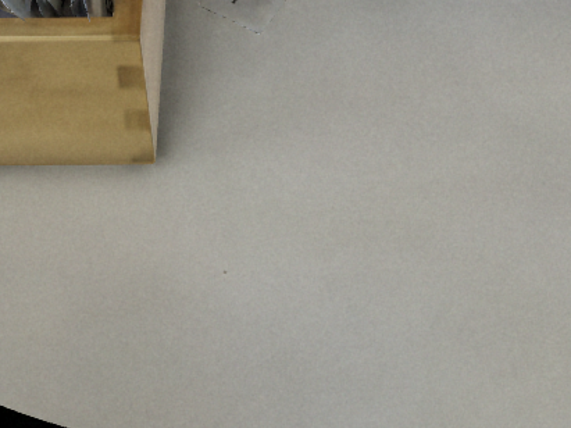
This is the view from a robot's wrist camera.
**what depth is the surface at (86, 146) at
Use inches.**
The depth is 14.0 inches.

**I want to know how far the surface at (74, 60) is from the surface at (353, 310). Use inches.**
Approximately 4.4 inches.

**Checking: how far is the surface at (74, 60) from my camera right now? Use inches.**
Somewhere near 12.6 inches.

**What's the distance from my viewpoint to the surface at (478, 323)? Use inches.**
13.1 inches, roughly.

